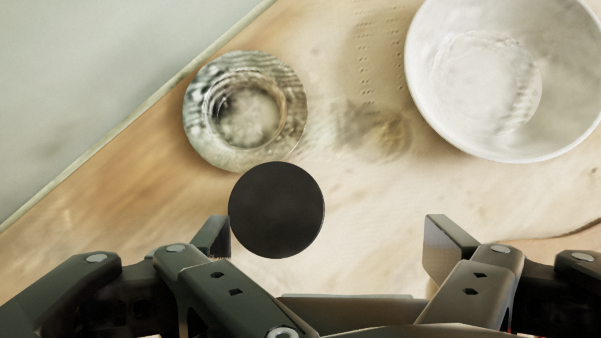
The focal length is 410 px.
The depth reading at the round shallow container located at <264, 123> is 33.1 centimeters.
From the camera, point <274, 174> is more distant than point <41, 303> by 13.2 centimeters.
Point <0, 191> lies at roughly 29.5 centimeters from the camera.
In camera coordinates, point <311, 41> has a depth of 34.4 centimeters.
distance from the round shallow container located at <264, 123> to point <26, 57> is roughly 16.3 centimeters
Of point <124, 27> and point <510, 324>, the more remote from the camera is point <124, 27>.
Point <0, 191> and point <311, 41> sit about 25.9 centimeters from each other.
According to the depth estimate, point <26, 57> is 22.0 centimeters from the camera.
